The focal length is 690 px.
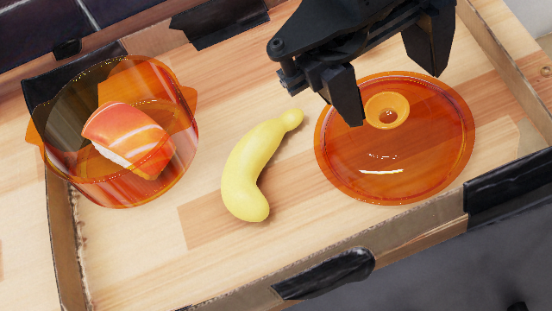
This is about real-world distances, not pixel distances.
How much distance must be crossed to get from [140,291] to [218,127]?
10.7cm

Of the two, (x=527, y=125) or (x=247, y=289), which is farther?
(x=527, y=125)

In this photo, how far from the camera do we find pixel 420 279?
38.8 centimetres

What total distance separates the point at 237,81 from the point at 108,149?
0.090 m

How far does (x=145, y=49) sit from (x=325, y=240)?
18.7cm

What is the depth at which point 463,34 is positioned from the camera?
1.313ft

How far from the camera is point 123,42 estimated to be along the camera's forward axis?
0.443m

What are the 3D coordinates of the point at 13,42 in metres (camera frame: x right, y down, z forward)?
(-0.182, -0.078, 0.473)

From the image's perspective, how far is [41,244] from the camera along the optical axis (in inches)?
15.68

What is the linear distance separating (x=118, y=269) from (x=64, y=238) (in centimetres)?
3.6

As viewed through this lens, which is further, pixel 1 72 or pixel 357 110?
pixel 1 72

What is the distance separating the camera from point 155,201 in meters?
0.393

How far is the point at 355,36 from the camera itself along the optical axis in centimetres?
29.9

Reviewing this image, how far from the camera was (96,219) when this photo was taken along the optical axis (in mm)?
398

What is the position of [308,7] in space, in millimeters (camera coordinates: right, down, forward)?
(14, -64, 301)

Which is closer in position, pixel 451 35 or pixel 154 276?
pixel 451 35

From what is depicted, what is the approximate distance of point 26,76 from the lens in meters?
0.482

